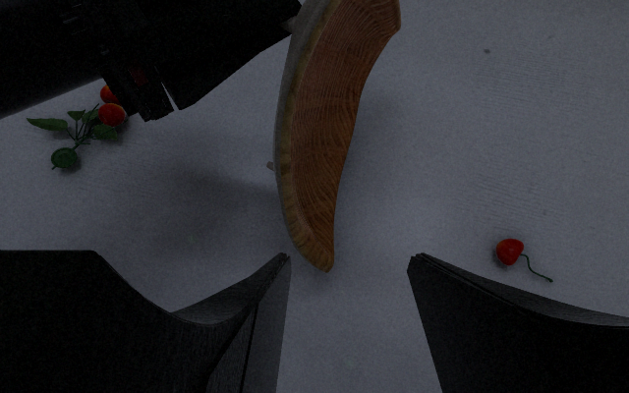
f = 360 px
How far is it, along the gripper's heading, from the fingertips to the red cherry at (513, 248) in centimetres? Answer: 10.8
How far is it, along the gripper's heading, from the fingertips to the triangular dish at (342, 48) in centimetres? Answer: 19.9
How far is it, along the gripper's heading, from the fingertips to the point at (322, 343) in centimetres? Answer: 5.3
How far is it, along the gripper's heading, from the fingertips to the point at (157, 87) in centimetres? Answer: 7.8
